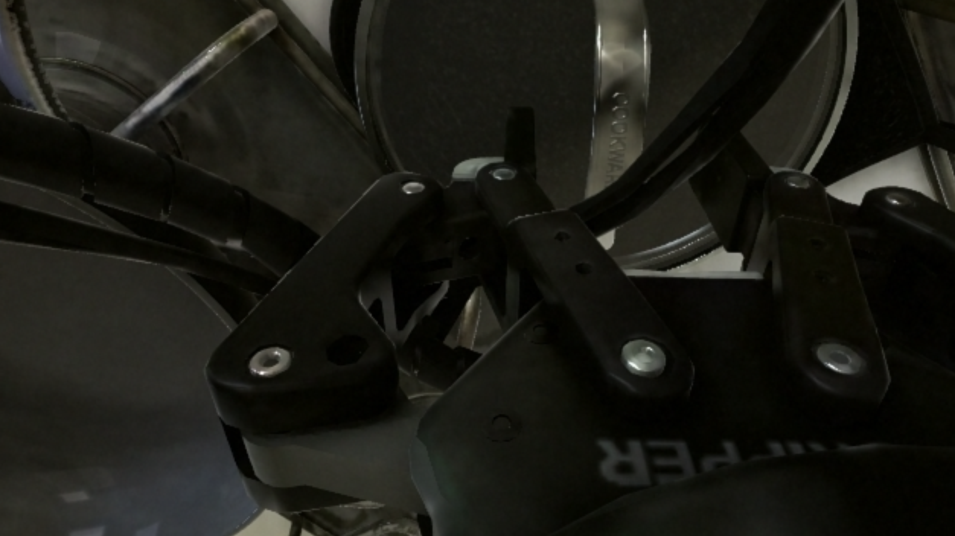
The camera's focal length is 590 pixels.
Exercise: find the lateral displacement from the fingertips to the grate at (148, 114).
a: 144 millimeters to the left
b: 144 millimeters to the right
a
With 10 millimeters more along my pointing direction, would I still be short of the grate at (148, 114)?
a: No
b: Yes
b
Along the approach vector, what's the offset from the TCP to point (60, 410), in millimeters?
18 millimeters
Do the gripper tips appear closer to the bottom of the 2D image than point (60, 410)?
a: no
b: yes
a
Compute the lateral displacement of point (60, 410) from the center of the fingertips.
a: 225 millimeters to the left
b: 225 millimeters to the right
a
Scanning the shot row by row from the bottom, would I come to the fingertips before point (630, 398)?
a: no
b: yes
a
